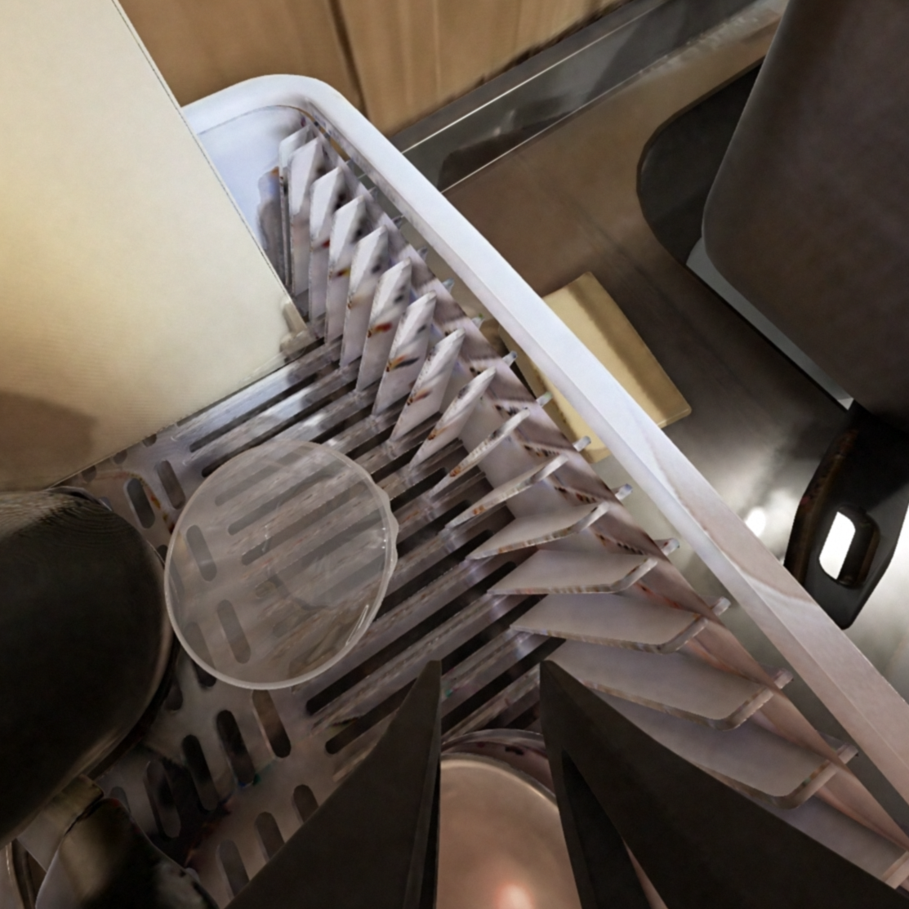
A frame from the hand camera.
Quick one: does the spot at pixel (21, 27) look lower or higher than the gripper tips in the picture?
Higher

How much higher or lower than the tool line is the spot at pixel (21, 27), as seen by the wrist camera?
Up 166 millimeters

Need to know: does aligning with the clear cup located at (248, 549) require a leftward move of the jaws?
Yes

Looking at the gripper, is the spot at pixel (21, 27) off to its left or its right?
Left

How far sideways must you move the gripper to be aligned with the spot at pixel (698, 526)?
Right 54 millimeters

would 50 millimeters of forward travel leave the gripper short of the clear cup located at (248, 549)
Yes

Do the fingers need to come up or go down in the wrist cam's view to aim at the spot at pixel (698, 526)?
Up

